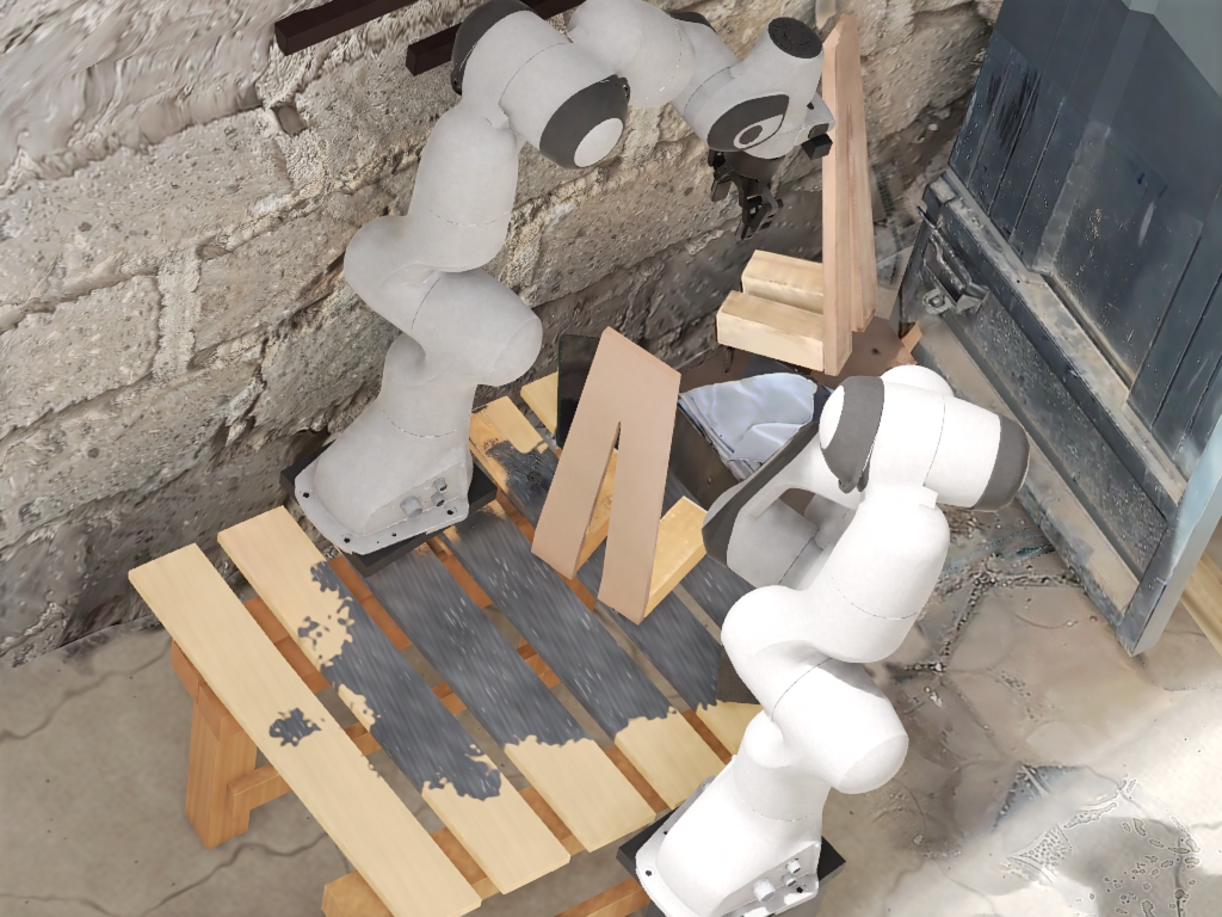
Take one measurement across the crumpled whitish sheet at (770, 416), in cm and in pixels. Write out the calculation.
Physical size: about 15.6 cm
Edges: (701, 429), (813, 409)
Size in the image = sqrt((813 - 701)^2 + (429 - 409)^2) = 114 px
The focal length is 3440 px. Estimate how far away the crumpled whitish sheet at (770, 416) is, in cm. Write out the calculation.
Depth = focal length * physical size / size in the image = 3440 * 15.6 / 114 = 470.7 cm
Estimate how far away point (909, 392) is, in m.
3.504
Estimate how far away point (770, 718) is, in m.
3.790
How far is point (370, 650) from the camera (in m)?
4.095
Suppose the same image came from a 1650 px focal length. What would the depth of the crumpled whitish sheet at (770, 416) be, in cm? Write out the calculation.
Depth = focal length * physical size / size in the image = 1650 * 15.6 / 114 = 225.8 cm
